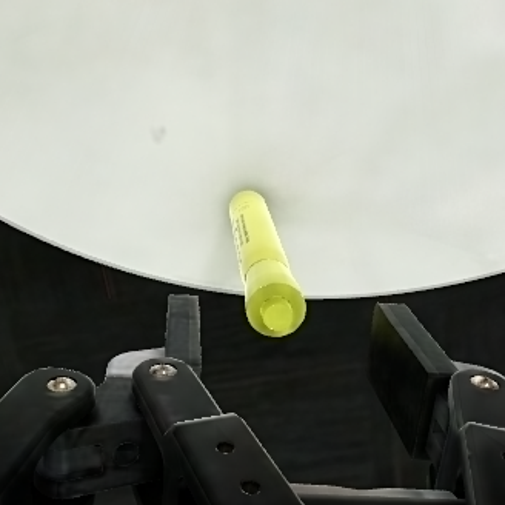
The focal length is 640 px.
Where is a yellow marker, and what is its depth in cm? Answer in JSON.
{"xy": [248, 233], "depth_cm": 24.2}
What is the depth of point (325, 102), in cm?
28.5
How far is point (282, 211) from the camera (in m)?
0.303
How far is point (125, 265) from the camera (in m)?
0.314
